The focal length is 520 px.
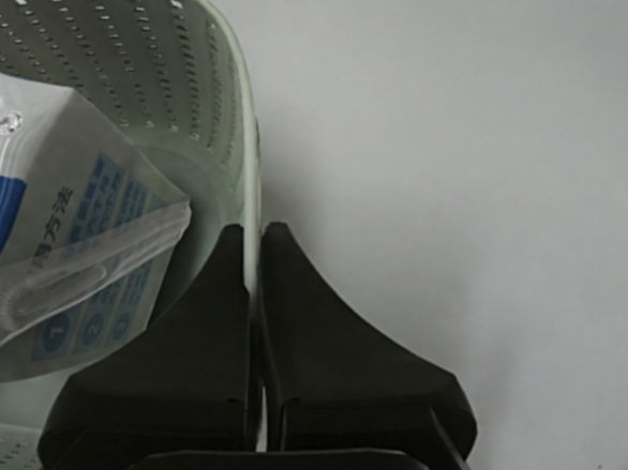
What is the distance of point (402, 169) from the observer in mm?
235

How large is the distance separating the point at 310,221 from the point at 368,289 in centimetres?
4.0

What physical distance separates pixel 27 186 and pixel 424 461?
0.08 m

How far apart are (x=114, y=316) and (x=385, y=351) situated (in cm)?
10.6

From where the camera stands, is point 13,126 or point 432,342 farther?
point 432,342

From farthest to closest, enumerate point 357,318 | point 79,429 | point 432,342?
1. point 432,342
2. point 357,318
3. point 79,429

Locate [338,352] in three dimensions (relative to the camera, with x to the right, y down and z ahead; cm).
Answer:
(0.3, 1.6, 7.0)

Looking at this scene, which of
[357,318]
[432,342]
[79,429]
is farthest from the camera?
[432,342]

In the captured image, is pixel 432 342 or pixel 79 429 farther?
pixel 432 342

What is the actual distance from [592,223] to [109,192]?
0.22m

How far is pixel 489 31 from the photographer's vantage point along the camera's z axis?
0.794 ft

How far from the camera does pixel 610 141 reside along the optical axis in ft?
0.79

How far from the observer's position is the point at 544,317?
232 mm

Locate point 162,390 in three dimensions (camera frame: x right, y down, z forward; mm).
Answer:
(-16, 18, 56)

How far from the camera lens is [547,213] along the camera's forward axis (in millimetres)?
236

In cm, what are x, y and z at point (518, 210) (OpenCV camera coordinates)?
(9.6, -1.0, 23.5)

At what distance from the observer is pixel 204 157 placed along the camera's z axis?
0.635ft

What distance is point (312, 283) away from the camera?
9.1 centimetres

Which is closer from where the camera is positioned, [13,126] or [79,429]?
[79,429]

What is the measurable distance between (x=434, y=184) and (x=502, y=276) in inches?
2.09

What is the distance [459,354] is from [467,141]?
97mm

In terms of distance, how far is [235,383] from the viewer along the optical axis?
0.195 ft

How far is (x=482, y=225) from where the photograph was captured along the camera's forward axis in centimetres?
23.4
